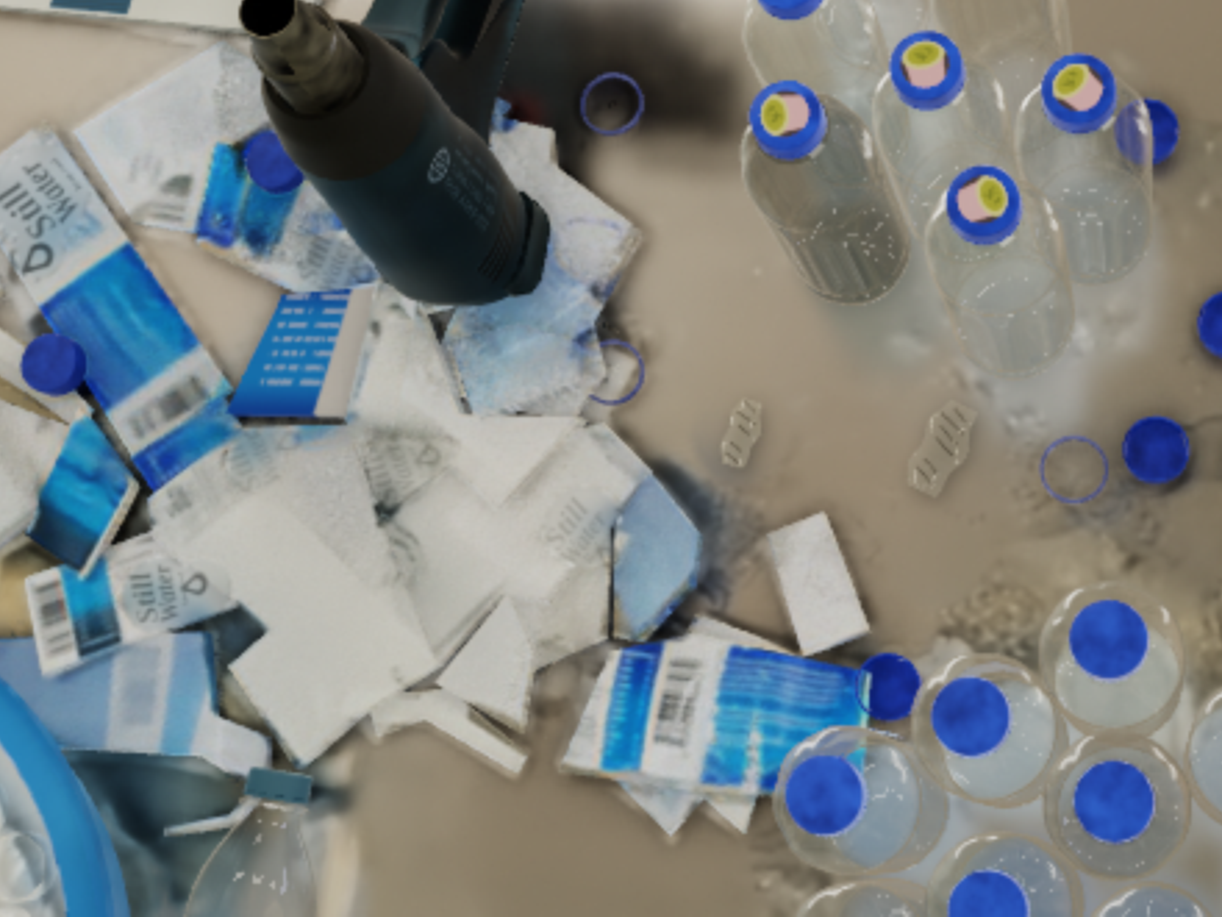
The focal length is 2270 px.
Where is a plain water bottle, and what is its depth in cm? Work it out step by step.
Pixel: (1109, 807)
Opposite edges: (1042, 805), (1191, 805)
Span in the image = 1191 - 1042 = 149 px
Real span ~ 5.5 cm
Depth = focal length * real span / span in the image = 2270 * 5.5 / 149 = 83.8 cm
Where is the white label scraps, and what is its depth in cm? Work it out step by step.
Pixel: (520, 512)
Opposite edges: (256, 708), (562, 417)
Span in the image = sqrt((562 - 256)**2 + (708 - 417)**2) = 422 px
Real span ~ 19.2 cm
Depth = focal length * real span / span in the image = 2270 * 19.2 / 422 = 103.3 cm
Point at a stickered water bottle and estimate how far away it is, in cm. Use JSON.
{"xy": [859, 257], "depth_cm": 97.6}
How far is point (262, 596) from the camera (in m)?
1.050
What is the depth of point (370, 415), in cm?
105.9
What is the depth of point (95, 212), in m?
1.112
